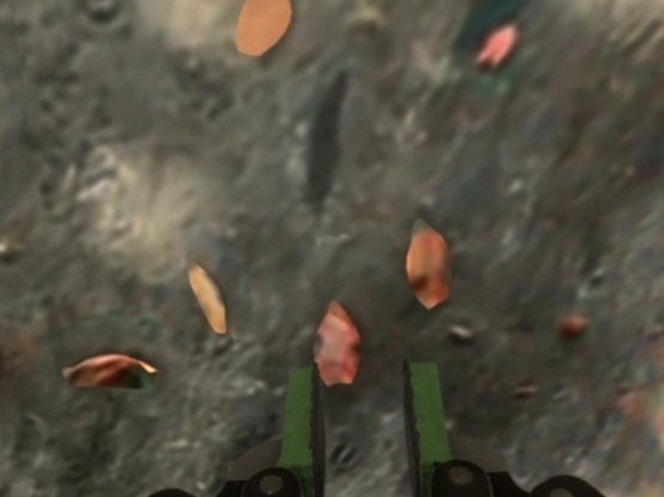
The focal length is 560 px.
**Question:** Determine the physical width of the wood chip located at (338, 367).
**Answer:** 1.3 centimeters

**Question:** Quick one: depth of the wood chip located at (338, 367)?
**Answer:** 17.1 centimeters

